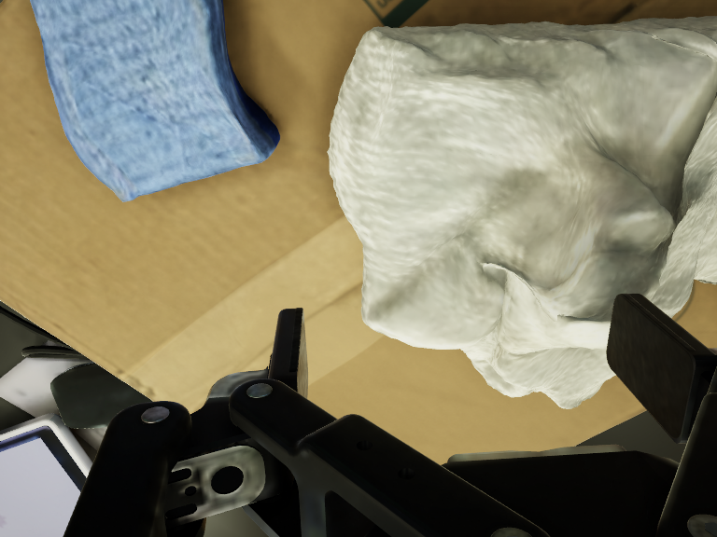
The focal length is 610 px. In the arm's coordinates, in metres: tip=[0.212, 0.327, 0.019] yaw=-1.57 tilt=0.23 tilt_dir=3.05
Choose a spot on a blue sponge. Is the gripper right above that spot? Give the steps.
Blue sponge: pixel (127, 89)
Where the gripper would land: (427, 211)
Offset right in the image ≈ -0.105 m
Offset up in the image ≈ 0.042 m
Image right, in the arm's axes = (cos(yaw), sin(yaw)) = (cos(-1.57), sin(-1.57)) = (0.001, -1.000)
Image up, in the arm's axes = (-sin(yaw), cos(yaw)) = (1.000, 0.001)
Move = offset right * image right + offset up * image up = -0.105 * (0.001, -1.000) + 0.042 * (1.000, 0.001) = (0.042, 0.105) m
Goal = tip + move = (0.212, 0.327) + (0.042, 0.105) = (0.254, 0.432) m
Distance to move = sqrt(0.042^2 + 0.105^2) = 0.113 m
Lined up (within 0.02 m)? 0.113 >= 0.02, so no
